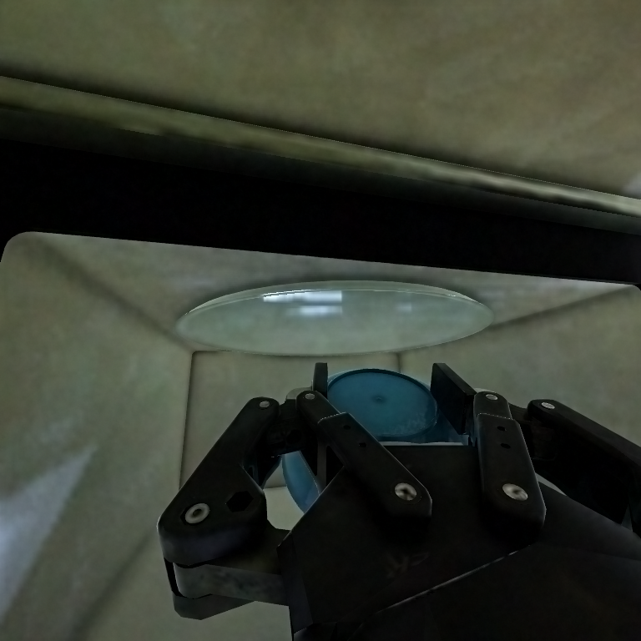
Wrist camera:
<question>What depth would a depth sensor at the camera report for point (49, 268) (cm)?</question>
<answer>about 13.2 cm</answer>
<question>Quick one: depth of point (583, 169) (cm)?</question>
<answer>about 16.8 cm</answer>
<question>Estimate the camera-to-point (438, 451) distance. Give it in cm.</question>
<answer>about 8.7 cm</answer>
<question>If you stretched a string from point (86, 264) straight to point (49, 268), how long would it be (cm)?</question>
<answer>about 1.4 cm</answer>
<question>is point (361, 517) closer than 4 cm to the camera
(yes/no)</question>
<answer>no</answer>
